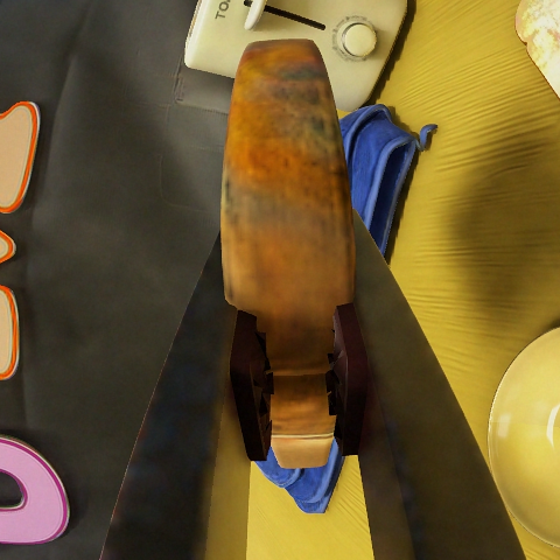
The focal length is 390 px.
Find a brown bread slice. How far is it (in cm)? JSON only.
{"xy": [299, 298], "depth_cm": 4.3}
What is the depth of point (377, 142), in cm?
25.3
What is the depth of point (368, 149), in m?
0.260
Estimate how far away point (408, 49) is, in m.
0.266
